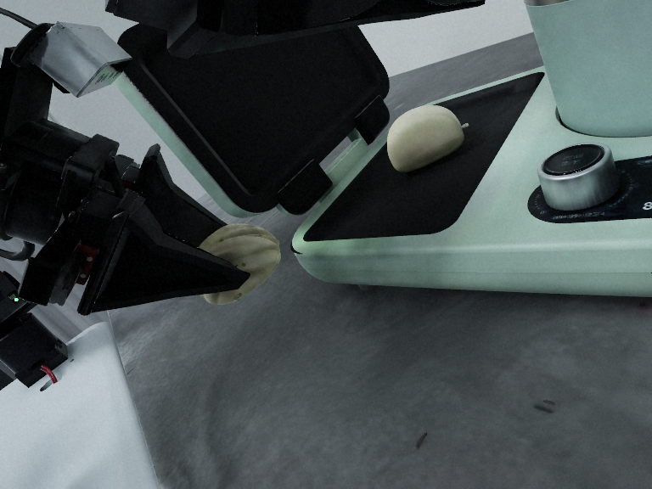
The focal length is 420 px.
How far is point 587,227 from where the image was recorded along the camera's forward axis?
19.7 centimetres

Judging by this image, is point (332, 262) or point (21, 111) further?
point (332, 262)

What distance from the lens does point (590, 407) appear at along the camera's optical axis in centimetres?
18.9

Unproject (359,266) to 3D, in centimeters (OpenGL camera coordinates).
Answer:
(2.3, -1.6, -29.7)

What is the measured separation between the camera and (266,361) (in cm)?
34.1

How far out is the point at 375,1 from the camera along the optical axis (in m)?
0.10

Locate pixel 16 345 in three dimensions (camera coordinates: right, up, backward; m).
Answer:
(-0.384, -0.126, -0.527)

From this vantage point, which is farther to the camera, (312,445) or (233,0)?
(312,445)

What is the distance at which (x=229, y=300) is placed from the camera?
25.3 centimetres

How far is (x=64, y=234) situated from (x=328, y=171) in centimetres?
25.5

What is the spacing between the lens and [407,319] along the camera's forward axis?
296mm

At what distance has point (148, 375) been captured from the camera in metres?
0.42

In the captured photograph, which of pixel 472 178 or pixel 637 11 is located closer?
pixel 637 11

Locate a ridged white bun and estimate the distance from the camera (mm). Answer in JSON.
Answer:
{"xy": [257, 258], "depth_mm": 249}

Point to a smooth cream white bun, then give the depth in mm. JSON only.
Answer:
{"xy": [410, 152], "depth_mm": 351}

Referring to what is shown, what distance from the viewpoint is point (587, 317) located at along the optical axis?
0.23 meters

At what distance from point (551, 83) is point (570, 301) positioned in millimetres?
142

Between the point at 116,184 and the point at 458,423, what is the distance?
21.8cm

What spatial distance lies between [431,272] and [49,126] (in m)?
0.23
